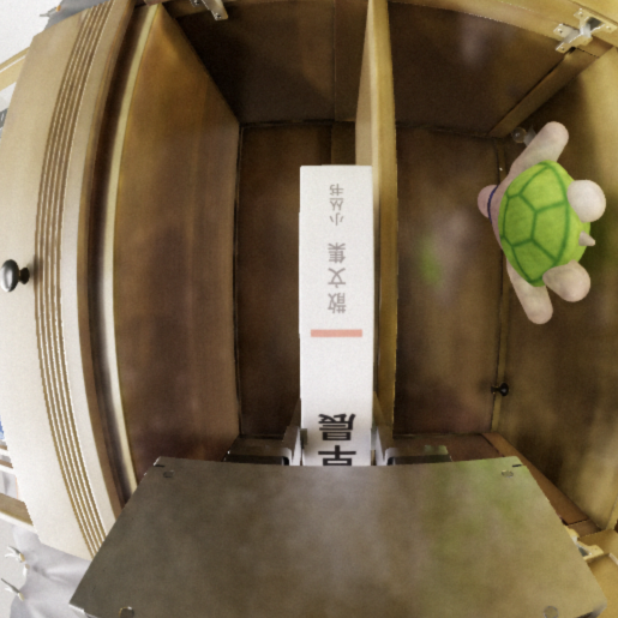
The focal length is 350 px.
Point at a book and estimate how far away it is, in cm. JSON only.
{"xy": [348, 289], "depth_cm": 16.7}
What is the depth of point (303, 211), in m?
0.161
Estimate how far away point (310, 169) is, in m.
0.158
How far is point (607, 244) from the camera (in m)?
0.298
